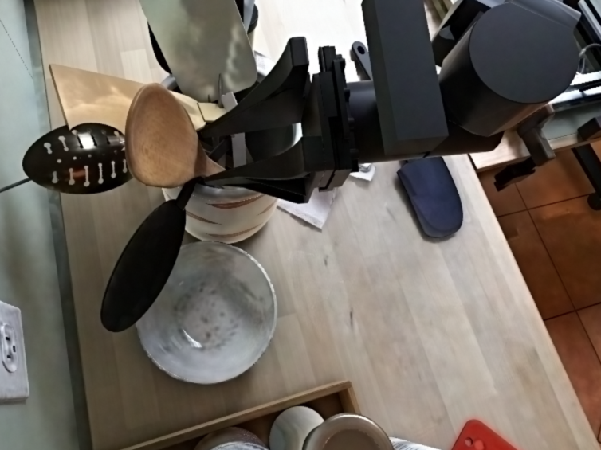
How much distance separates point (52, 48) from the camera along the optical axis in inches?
23.98

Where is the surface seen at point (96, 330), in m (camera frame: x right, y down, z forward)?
(-0.220, 0.113, 0.515)

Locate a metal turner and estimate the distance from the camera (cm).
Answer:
(189, 37), 41.1 cm

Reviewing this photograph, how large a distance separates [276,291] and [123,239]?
18.8 cm

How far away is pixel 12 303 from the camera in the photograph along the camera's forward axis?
1.214ft

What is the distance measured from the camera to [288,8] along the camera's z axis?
699 mm

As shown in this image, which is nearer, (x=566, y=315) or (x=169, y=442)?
(x=169, y=442)

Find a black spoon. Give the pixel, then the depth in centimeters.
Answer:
(138, 287), 38.3 centimeters

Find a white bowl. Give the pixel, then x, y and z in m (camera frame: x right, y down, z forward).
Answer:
[233, 314], at (-0.075, 0.099, 0.543)

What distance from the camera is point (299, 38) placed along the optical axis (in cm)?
28.8

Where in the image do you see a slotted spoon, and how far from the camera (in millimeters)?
(41, 160), 322 millimeters

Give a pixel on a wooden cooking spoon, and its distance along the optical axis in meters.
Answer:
(175, 139), 0.337 meters

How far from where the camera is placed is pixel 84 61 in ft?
2.01

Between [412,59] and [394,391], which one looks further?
[394,391]

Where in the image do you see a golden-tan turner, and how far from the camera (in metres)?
(101, 106), 0.365 metres

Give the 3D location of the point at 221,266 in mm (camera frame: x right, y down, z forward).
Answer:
(-88, 46, 539)

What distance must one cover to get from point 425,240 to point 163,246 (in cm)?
35.0

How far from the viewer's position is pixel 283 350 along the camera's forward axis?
21.48 inches

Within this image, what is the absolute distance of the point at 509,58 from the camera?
0.813ft

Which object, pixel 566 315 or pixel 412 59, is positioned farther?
pixel 566 315

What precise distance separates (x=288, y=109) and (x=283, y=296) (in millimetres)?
273

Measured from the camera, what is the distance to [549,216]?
176.1 centimetres

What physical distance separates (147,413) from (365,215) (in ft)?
1.10
